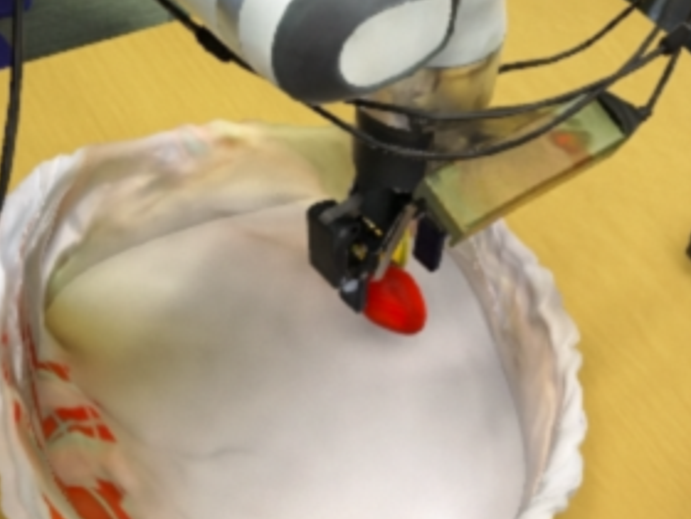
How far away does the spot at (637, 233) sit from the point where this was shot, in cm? 94.2cm.
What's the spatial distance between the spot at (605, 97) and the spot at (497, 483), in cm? 25.5cm.
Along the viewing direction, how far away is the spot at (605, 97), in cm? 69.5cm.
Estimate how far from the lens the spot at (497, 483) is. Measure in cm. 76.5cm.
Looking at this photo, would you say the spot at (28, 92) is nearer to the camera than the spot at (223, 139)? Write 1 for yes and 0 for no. 0
